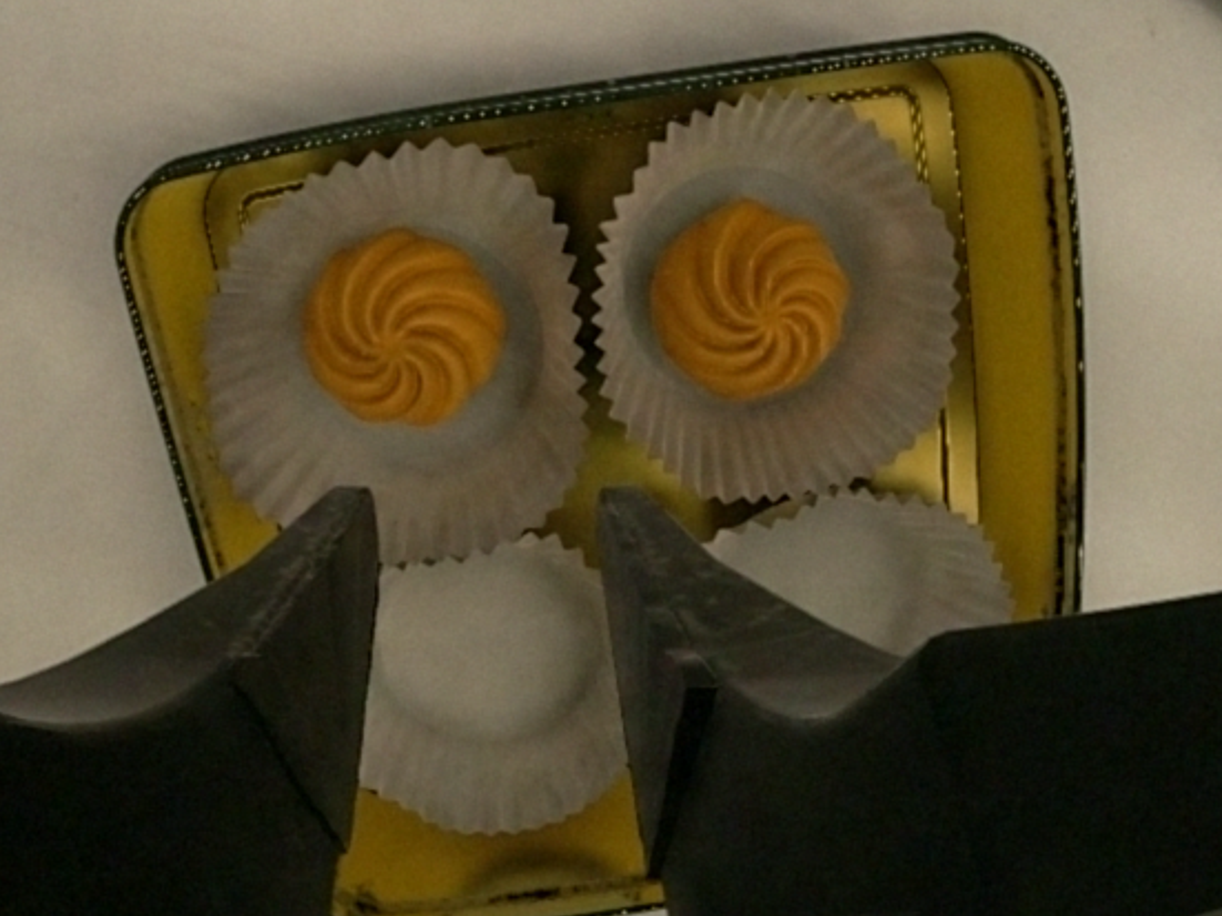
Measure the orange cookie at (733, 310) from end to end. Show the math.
Actual size ≈ 4.1 cm
Edges: (663, 351), (831, 255)
Size in pixels = √((831 - 663)² + (351 - 255)²) = 193 px
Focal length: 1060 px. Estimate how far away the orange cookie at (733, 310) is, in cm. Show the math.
Distance from the camera = focal length · actual size / size in pixels = 1060 · 4.1 / 193 = 22.5 cm
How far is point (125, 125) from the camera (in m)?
0.222
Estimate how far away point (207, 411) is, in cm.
20.6
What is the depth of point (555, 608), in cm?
24.7
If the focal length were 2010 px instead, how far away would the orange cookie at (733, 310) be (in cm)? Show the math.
Distance from the camera = focal length · actual size / size in pixels = 2010 · 4.1 / 193 = 42.7 cm
